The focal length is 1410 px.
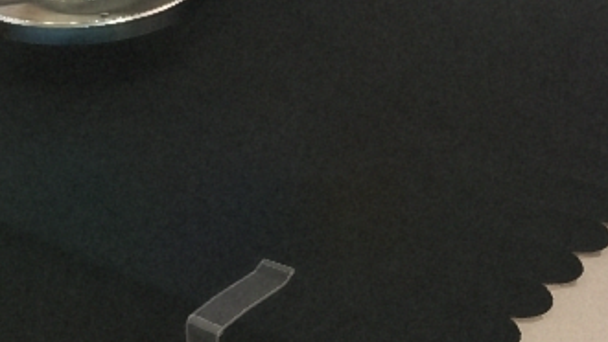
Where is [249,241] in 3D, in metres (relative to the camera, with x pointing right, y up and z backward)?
(-0.026, -0.034, -0.683)

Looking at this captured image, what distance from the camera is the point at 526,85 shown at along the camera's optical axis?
2.710ft

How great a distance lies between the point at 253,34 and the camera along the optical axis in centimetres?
88.7

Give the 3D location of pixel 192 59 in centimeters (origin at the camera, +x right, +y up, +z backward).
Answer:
(-6.7, 6.7, -85.5)

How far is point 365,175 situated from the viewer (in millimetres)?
737

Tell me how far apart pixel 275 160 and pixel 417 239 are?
10.4 centimetres

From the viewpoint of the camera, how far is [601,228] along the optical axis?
68.8 cm

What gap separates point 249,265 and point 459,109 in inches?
7.63

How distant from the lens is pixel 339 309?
63.5 centimetres

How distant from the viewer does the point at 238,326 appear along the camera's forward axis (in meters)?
0.63

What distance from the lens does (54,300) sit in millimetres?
696

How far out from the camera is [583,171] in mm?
739

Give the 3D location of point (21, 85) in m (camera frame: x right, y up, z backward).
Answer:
(-0.164, 0.050, -0.826)

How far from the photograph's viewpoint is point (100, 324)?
2.234ft
